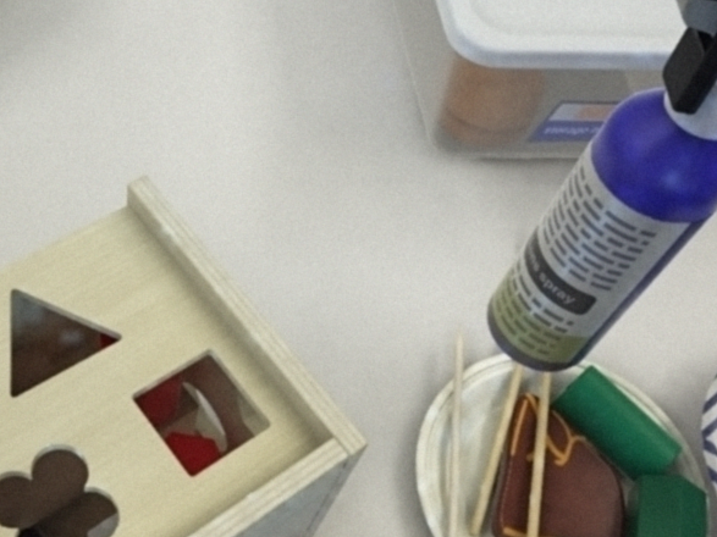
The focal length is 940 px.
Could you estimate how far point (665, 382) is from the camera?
1.714ft

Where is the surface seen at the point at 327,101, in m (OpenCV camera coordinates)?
(-0.020, -0.101, 0.583)

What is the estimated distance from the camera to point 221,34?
596mm

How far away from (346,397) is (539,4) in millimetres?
222

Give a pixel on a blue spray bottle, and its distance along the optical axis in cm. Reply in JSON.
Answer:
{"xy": [588, 256], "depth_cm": 35.3}

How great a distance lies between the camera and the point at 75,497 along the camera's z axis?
1.323 ft

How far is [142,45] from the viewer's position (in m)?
0.576

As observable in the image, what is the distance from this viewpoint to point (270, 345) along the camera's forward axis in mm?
322

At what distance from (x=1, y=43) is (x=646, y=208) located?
0.399m

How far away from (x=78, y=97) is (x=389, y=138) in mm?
185

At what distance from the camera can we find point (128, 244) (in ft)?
1.141

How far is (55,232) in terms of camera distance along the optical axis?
0.489 meters

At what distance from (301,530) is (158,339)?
0.096 m

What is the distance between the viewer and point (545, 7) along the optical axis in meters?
0.500

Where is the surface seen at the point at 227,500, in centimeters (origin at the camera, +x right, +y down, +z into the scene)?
(-4.3, 7.7, 30.1)
